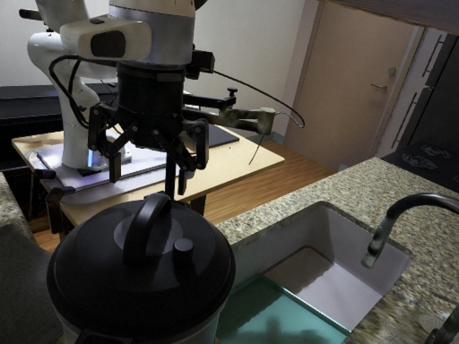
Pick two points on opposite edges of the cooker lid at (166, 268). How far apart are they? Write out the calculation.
True span ≈ 26.9 cm
Endpoints: (47, 268), (235, 268)
Span in pixels = 235 - 47 = 188 px
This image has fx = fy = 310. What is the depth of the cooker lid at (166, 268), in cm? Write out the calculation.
Distance = focal length × true span / span in pixels = 310 × 26.9 / 188 = 44.4 cm
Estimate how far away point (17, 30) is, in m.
1.791
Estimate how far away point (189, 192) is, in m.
1.055
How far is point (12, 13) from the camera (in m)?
1.742
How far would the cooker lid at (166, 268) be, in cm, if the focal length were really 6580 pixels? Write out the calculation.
Distance = focal length × true span / span in pixels = 6580 × 26.9 / 188 = 941.5 cm
